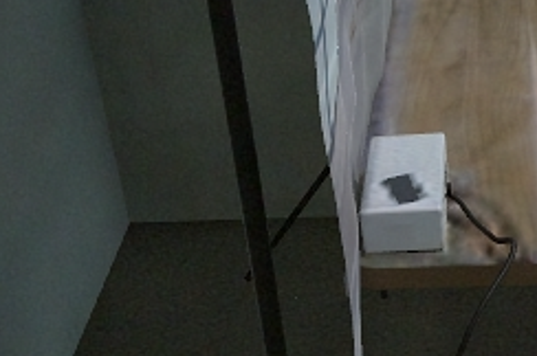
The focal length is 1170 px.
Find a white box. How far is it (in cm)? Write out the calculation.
Pixel: (395, 209)
Edge pixels: (363, 192), (446, 192)
Size in the image = 446 - 363 = 83 px
Actual size ≈ 7.4 cm
Distance = focal length · actual size / size in the image = 1170 · 7.4 / 83 = 104.3 cm
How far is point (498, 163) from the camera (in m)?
1.161
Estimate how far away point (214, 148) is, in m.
2.647
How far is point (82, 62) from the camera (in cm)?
246.8
